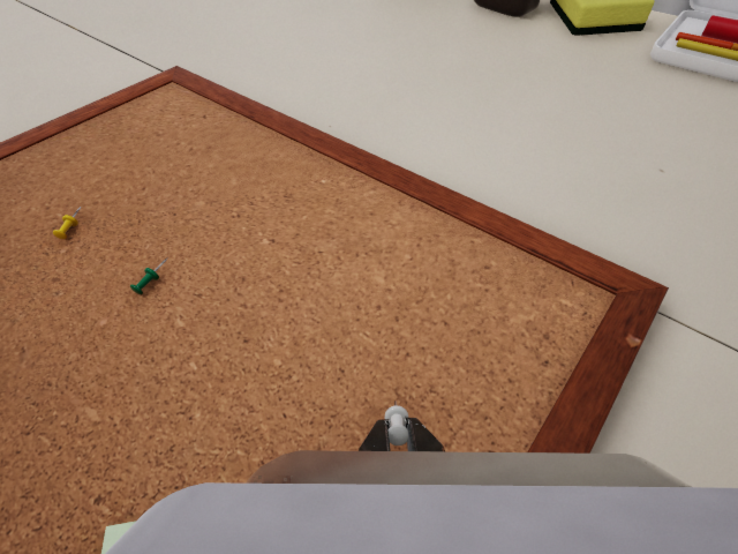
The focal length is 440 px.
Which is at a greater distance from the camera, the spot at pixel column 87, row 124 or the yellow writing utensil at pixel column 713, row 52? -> The yellow writing utensil at pixel column 713, row 52 is deeper.
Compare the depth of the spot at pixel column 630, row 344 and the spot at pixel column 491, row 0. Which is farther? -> It would be the spot at pixel column 491, row 0.
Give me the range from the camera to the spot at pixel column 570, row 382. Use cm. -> Approximately 18.3 cm.
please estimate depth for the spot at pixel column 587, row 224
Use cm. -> I'd say 26.5 cm.
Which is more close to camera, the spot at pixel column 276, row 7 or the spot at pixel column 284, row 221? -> The spot at pixel column 284, row 221 is closest.
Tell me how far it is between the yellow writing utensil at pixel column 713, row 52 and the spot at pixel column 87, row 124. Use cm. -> 51.3 cm
